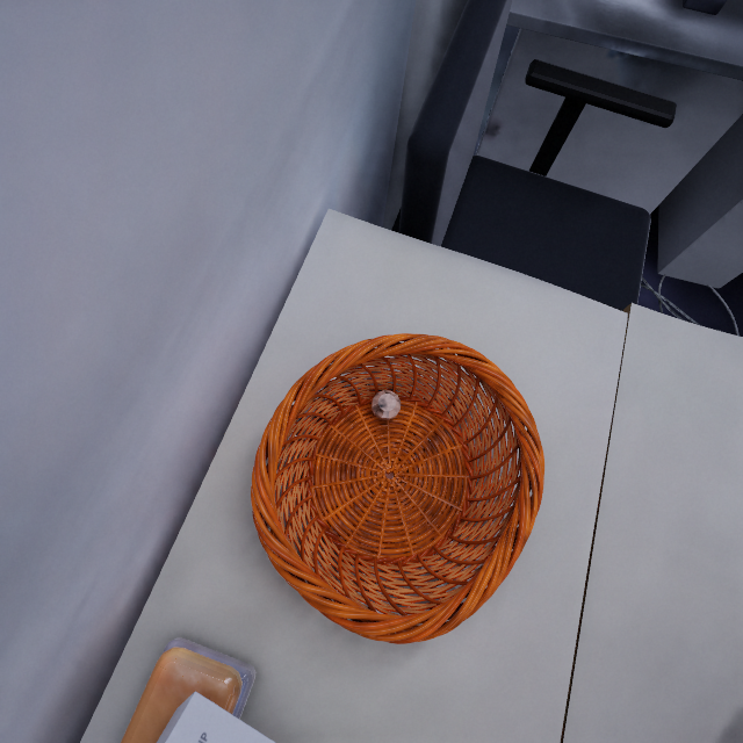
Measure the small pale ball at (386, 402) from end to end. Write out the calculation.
Real size ≈ 3.2 cm
Edge pixels: (386, 390), (386, 419)
Size in the image = 419 - 390 = 29 px
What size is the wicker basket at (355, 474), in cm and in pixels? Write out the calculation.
Real size ≈ 28.4 cm
Edge pixels: (307, 603), (489, 361)
Size in the image = sqrt((489 - 307)^2 + (603 - 361)^2) = 303 px
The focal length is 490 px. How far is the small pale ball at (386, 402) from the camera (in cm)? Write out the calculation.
Distance = focal length * real size / size in the image = 490 * 3.2 / 29 = 54.1 cm
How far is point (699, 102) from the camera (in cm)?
107.2
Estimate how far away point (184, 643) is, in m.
0.440
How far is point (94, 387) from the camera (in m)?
0.305
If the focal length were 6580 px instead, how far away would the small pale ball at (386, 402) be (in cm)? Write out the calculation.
Distance = focal length * real size / size in the image = 6580 * 3.2 / 29 = 726.1 cm
